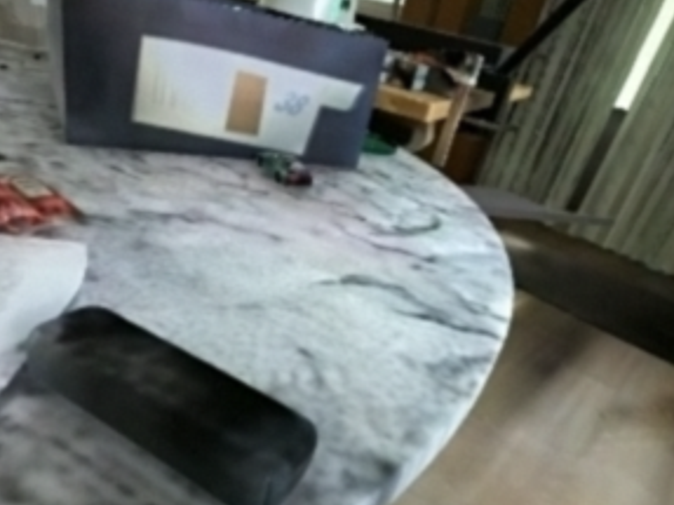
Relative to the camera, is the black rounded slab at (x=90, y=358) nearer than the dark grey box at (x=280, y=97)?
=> yes
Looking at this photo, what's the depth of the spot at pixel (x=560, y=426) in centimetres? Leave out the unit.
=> 150.8
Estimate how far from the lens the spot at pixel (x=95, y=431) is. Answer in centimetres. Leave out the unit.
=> 16.0
